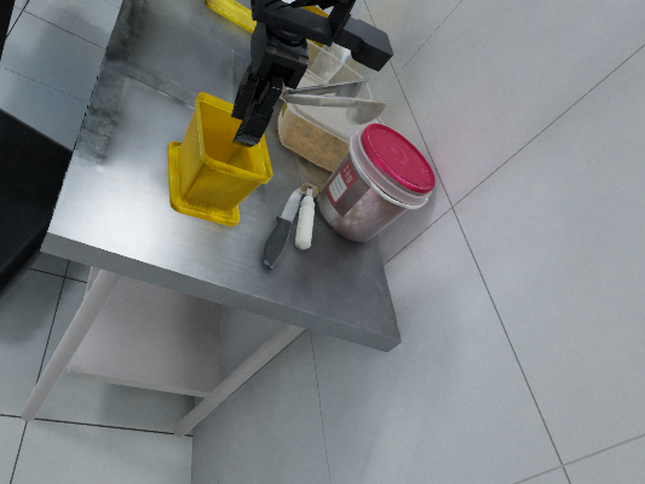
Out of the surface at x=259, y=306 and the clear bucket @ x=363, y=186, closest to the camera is the surface at x=259, y=306.
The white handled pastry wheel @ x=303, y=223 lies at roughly 87 centimeters from the camera.
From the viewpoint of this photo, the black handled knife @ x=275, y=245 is 81 centimeters away.
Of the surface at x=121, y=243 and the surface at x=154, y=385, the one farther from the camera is the surface at x=154, y=385.
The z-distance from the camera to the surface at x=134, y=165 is 75 centimeters.
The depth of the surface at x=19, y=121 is 150 centimeters.
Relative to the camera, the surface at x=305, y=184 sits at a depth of 97 centimeters.
